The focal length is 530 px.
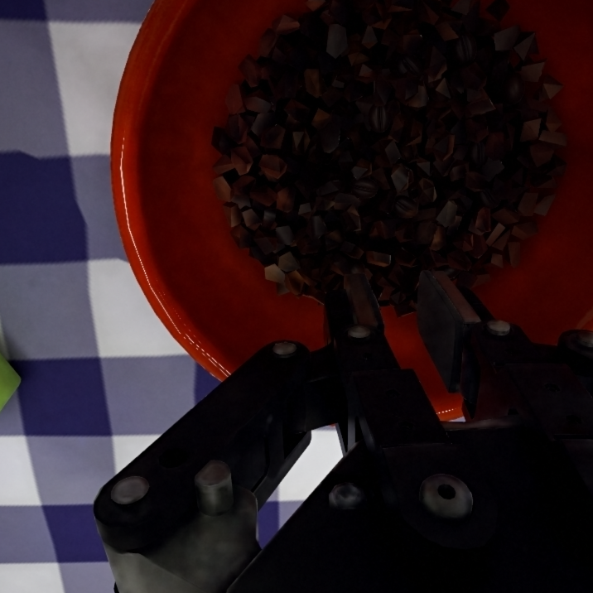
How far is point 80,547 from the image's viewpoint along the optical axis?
284mm

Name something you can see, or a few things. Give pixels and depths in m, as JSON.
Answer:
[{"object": "coffee beans", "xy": [277, 125], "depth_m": 0.178}]

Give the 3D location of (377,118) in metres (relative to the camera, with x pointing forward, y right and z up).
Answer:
(0.176, 0.027, 0.059)

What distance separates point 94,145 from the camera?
0.197 m

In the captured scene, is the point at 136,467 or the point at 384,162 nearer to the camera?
the point at 136,467

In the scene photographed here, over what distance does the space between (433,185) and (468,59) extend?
0.040 metres

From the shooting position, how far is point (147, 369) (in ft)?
0.784

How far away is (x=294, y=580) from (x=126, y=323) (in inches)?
6.94

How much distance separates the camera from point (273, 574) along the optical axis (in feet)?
0.234

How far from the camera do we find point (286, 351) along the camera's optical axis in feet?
0.387

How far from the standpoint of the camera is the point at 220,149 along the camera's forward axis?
18.2cm

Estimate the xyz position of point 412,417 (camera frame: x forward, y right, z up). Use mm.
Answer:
(91, 20, -21)

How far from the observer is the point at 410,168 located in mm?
193

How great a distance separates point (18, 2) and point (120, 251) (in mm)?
91

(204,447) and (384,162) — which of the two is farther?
(384,162)

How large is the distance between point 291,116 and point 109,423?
165mm

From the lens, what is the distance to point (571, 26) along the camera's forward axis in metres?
0.157

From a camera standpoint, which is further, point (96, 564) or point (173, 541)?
point (96, 564)
